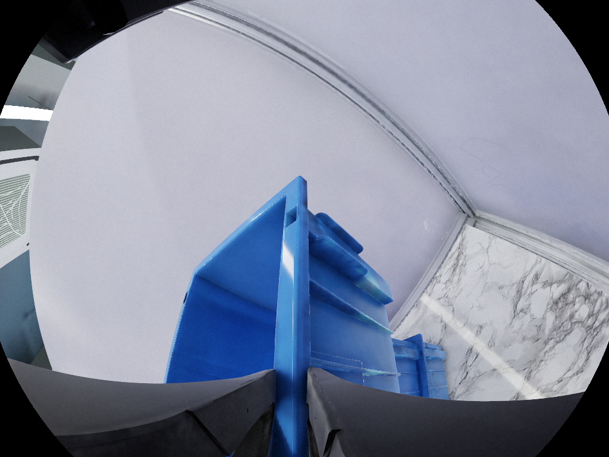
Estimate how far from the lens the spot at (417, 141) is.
14.6 inches
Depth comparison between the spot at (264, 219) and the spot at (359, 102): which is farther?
the spot at (359, 102)
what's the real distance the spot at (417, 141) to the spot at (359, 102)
5.5 inches
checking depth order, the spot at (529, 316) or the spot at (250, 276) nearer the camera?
the spot at (250, 276)
